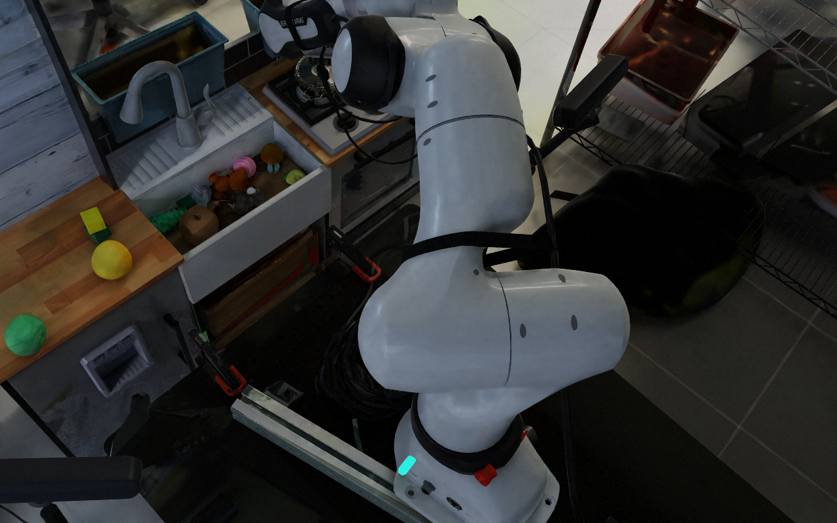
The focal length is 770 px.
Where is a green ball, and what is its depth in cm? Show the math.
Location: (32, 329)
Opposite edges: (11, 321), (39, 349)
Apparent span = sqrt((39 - 11)^2 + (349 - 321)^2) = 40 px
Real span: about 6.0 cm
Distance = focal length * real span / apparent span = 770 * 6.0 / 40 = 115.5 cm
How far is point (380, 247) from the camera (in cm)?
123.0
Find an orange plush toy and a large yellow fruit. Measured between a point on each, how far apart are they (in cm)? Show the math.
Orange plush toy: at (239, 175), depth: about 150.5 cm
Large yellow fruit: at (112, 252), depth: about 126.6 cm
Difference in the image plane: about 21.9 cm
Depth difference = 150.5 - 126.6 = 23.9 cm
Total distance = sqrt(difference in the image plane^2 + depth difference^2) = sqrt(21.9^2 + 23.9^2) = 32.4 cm
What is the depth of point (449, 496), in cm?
92.3
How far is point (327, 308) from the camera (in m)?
1.15
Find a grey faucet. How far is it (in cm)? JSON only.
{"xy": [131, 110], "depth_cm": 130.2}
